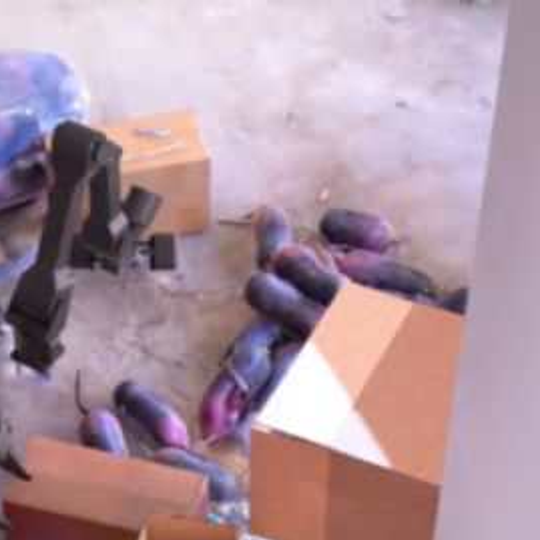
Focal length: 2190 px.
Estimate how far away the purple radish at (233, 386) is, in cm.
365.0
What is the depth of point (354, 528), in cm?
275.2
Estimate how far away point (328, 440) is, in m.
2.678
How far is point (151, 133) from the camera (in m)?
3.755
